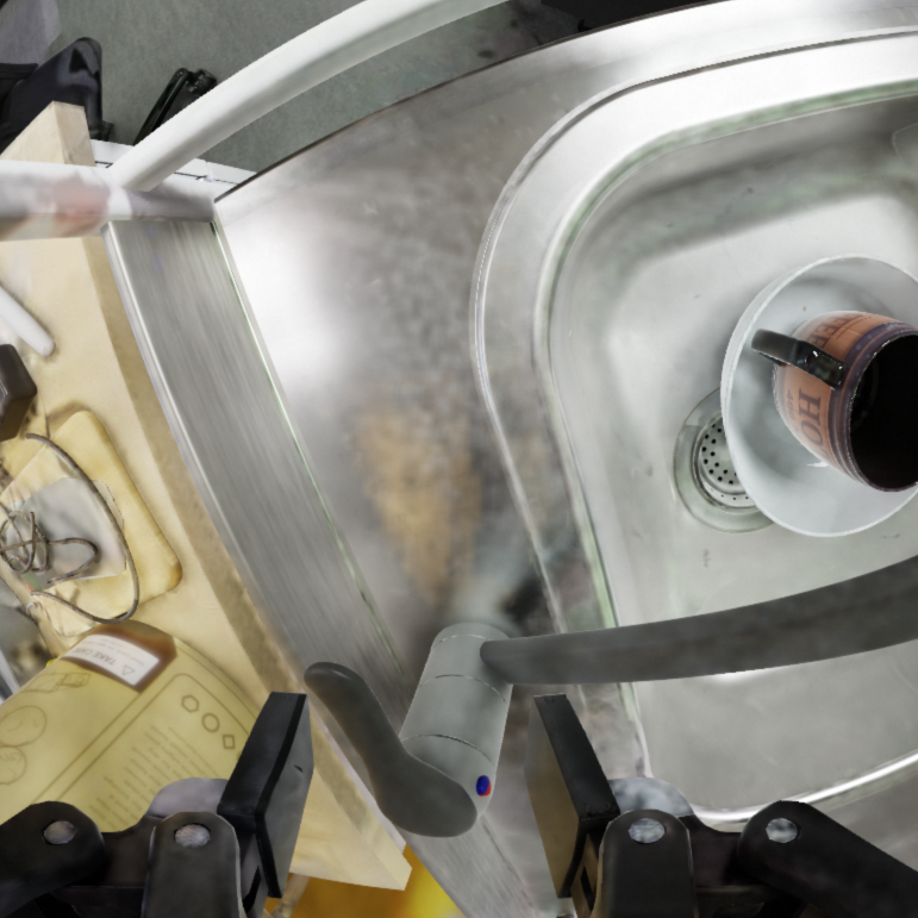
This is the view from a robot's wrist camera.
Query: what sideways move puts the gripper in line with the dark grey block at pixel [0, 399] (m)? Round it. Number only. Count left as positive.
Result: +0.25
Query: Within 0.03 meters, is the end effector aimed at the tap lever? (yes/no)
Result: no
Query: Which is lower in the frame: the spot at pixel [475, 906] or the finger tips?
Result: the spot at pixel [475, 906]
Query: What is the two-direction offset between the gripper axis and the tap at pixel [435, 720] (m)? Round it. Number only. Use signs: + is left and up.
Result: (-0.01, -0.06)
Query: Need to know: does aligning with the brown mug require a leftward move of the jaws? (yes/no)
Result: no
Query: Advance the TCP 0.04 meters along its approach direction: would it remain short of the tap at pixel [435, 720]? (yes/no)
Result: yes
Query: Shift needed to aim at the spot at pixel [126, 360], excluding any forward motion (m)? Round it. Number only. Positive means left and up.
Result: (+0.16, +0.09)
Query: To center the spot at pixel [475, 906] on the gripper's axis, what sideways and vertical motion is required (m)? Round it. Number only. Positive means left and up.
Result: (-0.04, -0.27)
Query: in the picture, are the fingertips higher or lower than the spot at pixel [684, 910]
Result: higher
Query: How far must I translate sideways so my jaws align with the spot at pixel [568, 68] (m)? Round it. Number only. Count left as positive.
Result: -0.06
